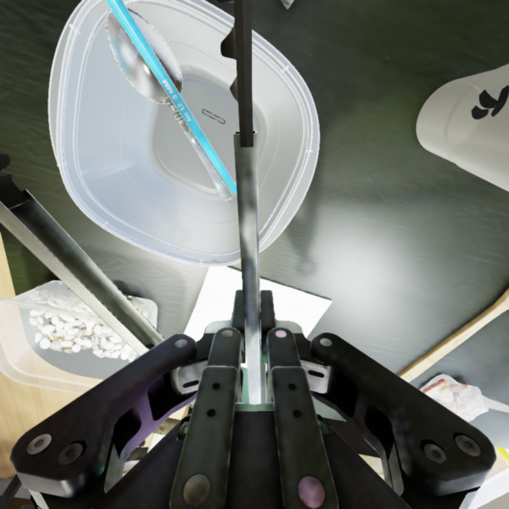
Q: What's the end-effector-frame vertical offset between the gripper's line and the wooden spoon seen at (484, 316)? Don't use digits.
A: Down by five inches
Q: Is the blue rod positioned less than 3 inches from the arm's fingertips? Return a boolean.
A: False
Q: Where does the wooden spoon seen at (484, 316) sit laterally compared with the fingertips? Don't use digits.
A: Right by twelve inches
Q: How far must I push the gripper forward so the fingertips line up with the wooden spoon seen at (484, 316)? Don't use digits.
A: Six inches
